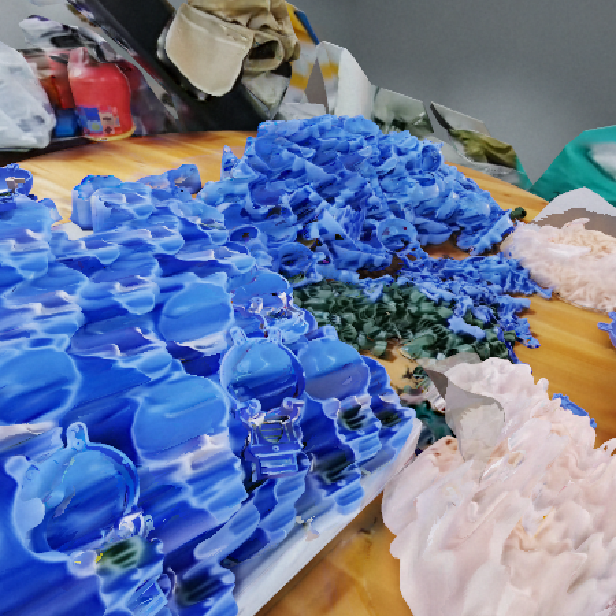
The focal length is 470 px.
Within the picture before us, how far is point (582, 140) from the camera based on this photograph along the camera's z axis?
3.814ft

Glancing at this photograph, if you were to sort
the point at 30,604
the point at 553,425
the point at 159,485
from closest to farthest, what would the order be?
the point at 30,604 → the point at 159,485 → the point at 553,425

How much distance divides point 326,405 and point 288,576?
11.3 cm

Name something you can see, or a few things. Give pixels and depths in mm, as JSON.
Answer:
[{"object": "blue plastic assembly", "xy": [267, 316], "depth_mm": 386}]

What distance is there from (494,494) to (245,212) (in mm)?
465

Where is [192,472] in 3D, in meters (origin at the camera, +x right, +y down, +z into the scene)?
(-0.068, 0.095, 0.289)

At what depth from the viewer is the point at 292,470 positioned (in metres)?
0.312

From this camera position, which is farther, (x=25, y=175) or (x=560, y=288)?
(x=560, y=288)

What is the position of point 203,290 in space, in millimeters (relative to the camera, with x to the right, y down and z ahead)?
(-84, -16, 378)

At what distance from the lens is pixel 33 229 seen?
0.406 metres

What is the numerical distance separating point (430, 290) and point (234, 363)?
0.309 metres

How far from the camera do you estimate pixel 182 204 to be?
536 millimetres

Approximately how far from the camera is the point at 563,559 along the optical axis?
0.306 meters

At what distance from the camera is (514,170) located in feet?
4.717

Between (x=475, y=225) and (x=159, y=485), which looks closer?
(x=159, y=485)

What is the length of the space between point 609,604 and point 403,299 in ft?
1.068

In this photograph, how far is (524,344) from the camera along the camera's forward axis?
1.833 feet

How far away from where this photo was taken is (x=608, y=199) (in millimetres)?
1120
